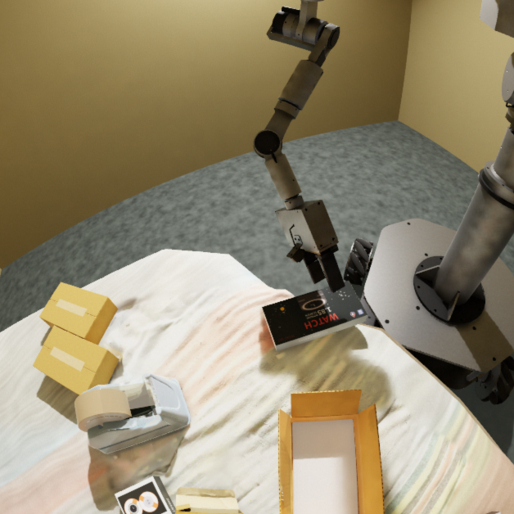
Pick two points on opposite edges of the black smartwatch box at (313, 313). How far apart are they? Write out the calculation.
Physical size: about 20.1 cm
Edges: (268, 329), (359, 299)
Apparent size = sqrt((359 - 268)^2 + (329 - 299)^2) = 96 px
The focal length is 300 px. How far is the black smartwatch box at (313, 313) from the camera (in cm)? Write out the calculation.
Depth = focal length * physical size / apparent size = 300 * 20.1 / 96 = 62.8 cm
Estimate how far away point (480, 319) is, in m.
0.73
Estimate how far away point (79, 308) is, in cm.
62.7
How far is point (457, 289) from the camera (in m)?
0.70
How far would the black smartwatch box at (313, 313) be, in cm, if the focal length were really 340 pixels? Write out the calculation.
Depth = focal length * physical size / apparent size = 340 * 20.1 / 96 = 71.2 cm
